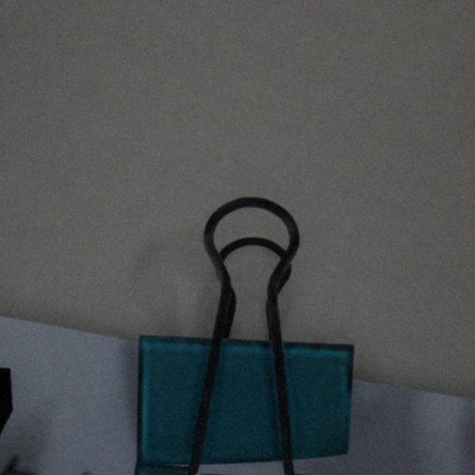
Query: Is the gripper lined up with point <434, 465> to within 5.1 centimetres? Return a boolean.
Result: true
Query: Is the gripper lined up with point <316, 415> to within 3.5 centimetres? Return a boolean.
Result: true
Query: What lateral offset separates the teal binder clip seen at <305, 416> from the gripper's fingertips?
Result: right by 1.0 centimetres
